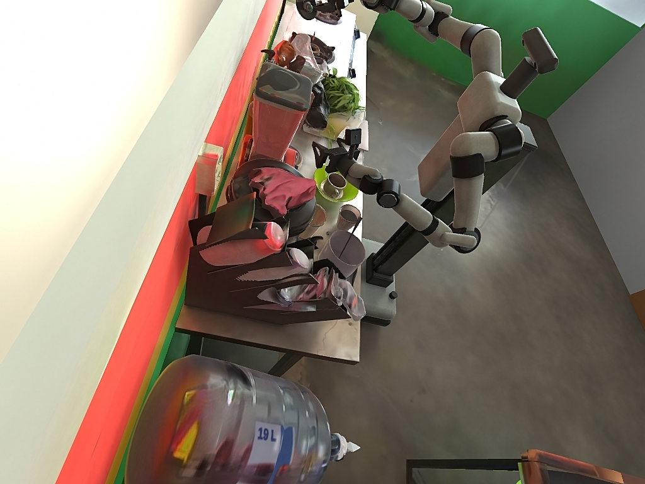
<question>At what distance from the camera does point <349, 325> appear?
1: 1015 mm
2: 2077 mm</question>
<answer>1</answer>
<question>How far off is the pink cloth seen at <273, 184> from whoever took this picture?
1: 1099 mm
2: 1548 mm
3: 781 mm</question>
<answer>3</answer>
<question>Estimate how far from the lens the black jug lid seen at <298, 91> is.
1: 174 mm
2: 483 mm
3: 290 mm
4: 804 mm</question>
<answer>4</answer>
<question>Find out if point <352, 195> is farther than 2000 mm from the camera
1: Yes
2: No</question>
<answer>2</answer>
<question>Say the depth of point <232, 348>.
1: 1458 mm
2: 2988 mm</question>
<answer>1</answer>
